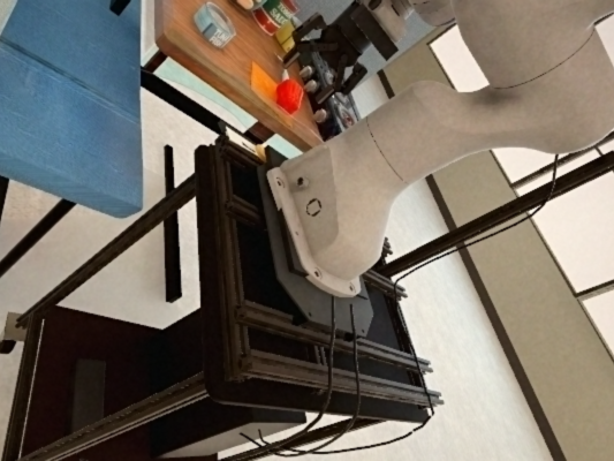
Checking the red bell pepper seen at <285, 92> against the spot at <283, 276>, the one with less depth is the spot at <283, 276>.
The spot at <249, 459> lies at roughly 928 mm from the camera.
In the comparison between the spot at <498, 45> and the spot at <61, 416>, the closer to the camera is the spot at <498, 45>.
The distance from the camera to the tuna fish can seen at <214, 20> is 673 mm.
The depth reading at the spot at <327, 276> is 560 mm.
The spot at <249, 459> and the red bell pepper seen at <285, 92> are 759 mm apart.
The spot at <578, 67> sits 459 mm from the camera.
